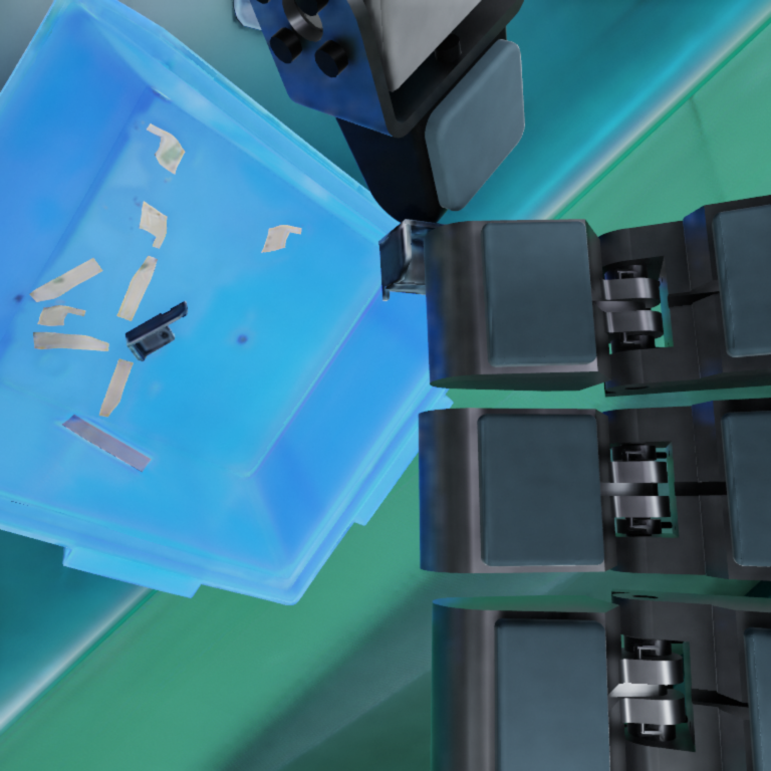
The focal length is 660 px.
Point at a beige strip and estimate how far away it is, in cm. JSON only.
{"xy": [90, 267], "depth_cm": 20.5}
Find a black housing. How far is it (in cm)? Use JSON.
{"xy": [143, 340], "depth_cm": 21.8}
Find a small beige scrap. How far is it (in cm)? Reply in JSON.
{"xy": [59, 314], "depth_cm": 20.7}
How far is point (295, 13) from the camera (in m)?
0.084
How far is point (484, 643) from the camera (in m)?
0.094
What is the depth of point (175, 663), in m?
0.315
